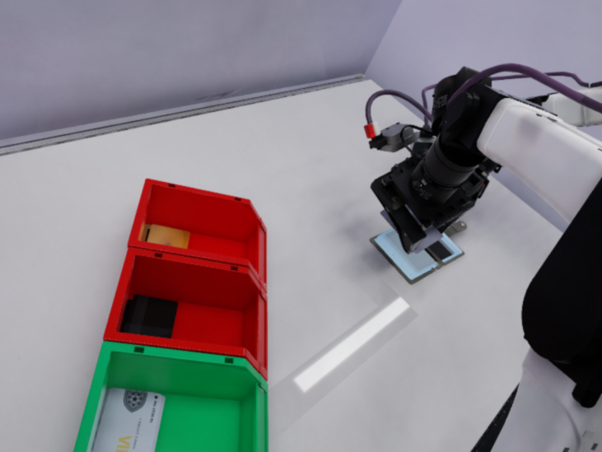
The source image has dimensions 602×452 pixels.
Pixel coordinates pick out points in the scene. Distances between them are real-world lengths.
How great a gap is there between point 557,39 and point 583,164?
79.8 cm

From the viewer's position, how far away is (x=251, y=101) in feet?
3.39

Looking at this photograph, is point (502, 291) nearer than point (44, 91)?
No

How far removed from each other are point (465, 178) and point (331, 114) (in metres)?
0.56

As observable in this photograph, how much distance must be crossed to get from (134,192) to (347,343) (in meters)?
0.38

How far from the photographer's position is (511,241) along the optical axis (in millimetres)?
963

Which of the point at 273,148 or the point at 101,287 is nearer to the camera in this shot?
the point at 101,287

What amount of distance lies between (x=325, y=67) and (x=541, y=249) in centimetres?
64.4

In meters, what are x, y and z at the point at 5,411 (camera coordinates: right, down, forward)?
(-0.286, 0.179, 0.466)

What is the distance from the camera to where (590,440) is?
0.965ft

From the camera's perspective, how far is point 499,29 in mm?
1048

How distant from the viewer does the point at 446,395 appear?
0.65 metres

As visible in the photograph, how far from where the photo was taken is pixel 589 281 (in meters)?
0.28

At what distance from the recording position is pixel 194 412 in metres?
0.52

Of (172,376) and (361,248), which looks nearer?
(172,376)

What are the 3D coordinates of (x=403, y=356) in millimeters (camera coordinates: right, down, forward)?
(144, 183, 673)

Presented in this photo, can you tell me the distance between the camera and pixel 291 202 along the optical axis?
0.82m
